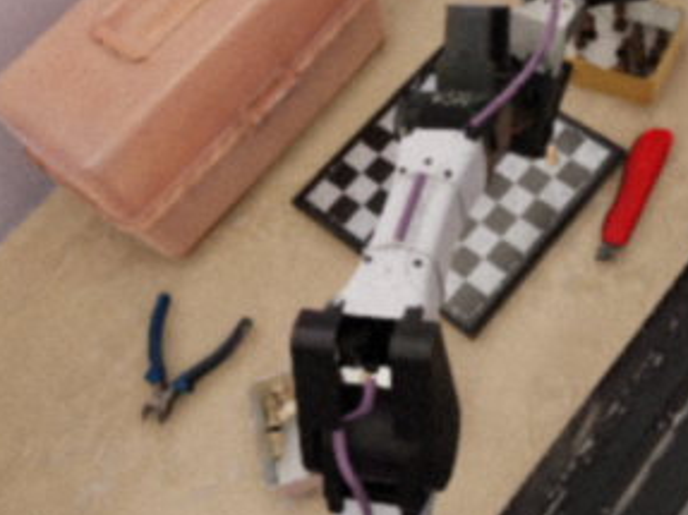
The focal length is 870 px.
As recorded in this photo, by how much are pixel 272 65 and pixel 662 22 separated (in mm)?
474

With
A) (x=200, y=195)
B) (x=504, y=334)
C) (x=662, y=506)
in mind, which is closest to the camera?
(x=662, y=506)

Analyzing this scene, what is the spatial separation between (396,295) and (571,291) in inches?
16.74

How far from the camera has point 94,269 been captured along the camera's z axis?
3.628ft

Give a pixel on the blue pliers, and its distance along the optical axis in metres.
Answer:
(161, 398), 0.987 metres

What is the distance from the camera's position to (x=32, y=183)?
1.176 meters

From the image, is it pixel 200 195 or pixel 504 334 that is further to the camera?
pixel 200 195

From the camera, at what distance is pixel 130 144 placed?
2.972 feet

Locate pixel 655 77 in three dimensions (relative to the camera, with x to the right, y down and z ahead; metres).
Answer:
(0.359, -0.208, 0.949)

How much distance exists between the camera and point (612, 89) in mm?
988

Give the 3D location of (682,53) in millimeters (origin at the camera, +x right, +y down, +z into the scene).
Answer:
(412, -249, 999)

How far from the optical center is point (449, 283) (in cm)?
94.1

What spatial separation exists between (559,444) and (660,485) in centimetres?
10.8

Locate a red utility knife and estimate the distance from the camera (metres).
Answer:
(617, 228), 0.913 metres

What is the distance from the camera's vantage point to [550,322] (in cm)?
90.6

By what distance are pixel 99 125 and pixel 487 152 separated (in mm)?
433

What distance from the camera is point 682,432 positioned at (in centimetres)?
81.0

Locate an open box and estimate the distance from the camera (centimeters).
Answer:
(281,480), 91.8 centimeters

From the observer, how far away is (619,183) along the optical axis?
951 millimetres
